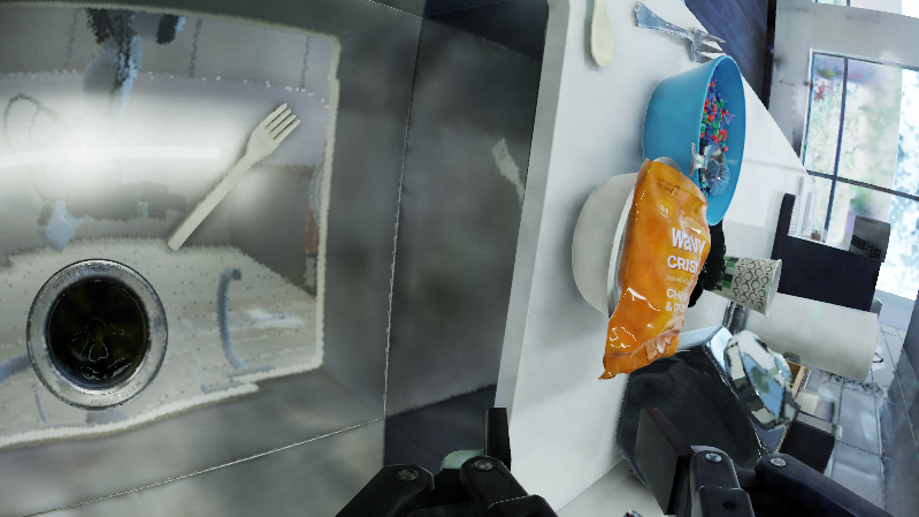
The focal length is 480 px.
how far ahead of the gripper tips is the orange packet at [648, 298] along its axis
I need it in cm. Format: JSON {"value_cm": 17.1}
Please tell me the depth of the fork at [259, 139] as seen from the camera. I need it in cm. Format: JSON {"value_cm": 33.2}
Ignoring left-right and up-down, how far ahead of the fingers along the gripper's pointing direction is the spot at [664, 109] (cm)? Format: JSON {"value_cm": 27.0}
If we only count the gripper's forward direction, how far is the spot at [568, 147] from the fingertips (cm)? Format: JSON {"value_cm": 20.8}
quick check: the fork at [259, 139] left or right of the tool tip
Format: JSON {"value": "left"}
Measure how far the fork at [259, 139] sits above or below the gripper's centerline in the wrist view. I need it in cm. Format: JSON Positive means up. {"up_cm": 13.8}
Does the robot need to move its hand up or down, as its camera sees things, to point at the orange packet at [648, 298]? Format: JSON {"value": "up"}
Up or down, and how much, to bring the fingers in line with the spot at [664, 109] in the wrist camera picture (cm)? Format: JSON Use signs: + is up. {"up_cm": 17.3}
